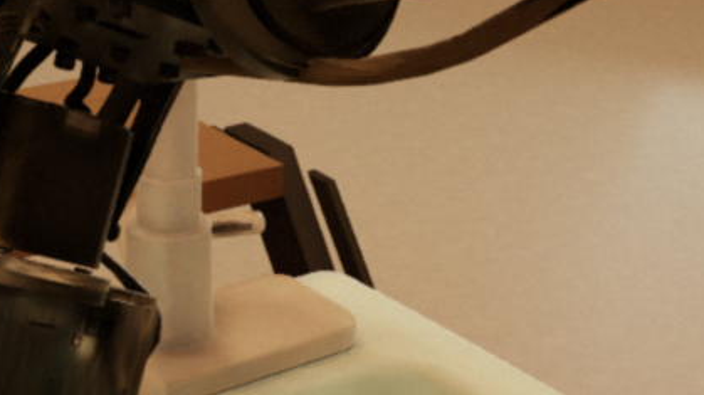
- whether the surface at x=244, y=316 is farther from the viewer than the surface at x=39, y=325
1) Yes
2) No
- 1
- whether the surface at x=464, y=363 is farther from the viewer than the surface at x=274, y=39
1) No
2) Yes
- 2
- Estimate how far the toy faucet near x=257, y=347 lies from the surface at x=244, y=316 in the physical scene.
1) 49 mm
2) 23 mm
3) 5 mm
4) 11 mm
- 2
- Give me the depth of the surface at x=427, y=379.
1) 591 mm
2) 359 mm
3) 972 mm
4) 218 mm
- 1
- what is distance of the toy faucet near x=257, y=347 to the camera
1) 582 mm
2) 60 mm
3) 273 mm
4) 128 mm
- 1
